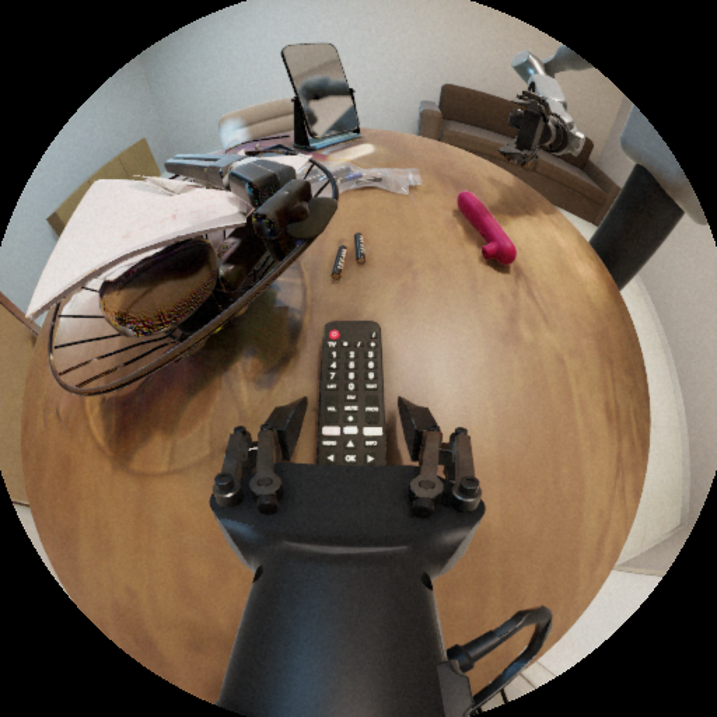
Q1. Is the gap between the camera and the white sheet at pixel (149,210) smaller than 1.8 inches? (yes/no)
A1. no

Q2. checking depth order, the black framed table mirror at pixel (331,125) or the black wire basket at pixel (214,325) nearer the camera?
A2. black wire basket

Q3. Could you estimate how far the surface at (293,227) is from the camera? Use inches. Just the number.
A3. 5.2

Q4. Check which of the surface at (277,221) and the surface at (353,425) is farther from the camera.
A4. surface at (353,425)

